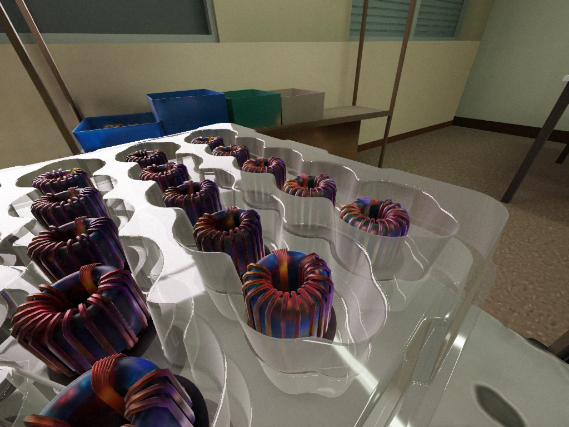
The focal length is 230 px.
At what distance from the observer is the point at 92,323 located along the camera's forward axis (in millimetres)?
65

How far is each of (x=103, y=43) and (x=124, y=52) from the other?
0.090m

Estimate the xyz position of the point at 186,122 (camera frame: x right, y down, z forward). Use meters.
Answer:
(-0.470, -0.435, 1.086)

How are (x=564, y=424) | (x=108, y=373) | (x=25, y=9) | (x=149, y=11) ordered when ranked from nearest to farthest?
(x=108, y=373), (x=564, y=424), (x=25, y=9), (x=149, y=11)

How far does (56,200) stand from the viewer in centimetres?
13.0

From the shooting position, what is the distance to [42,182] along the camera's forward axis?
14.4 cm

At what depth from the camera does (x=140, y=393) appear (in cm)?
4.8

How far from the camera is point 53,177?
0.515ft

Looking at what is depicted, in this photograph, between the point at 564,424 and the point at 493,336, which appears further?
the point at 493,336

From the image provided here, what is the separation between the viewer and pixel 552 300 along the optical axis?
2.989 feet

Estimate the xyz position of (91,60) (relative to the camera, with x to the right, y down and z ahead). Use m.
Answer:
(-0.971, -0.770, 1.143)

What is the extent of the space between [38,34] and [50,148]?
51.7 centimetres

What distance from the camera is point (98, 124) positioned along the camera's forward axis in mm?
1210

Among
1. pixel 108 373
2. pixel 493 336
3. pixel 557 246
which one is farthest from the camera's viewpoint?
pixel 557 246

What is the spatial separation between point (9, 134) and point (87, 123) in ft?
1.167

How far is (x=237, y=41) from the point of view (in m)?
1.428

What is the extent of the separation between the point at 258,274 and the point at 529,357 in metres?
0.130

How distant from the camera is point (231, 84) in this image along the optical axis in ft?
4.992

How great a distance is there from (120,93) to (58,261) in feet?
5.181

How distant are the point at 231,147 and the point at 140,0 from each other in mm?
1664

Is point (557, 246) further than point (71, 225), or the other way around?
point (557, 246)

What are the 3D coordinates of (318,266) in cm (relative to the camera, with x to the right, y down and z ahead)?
(1.1, 1.8, 7.5)

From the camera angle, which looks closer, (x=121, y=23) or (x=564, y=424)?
(x=564, y=424)
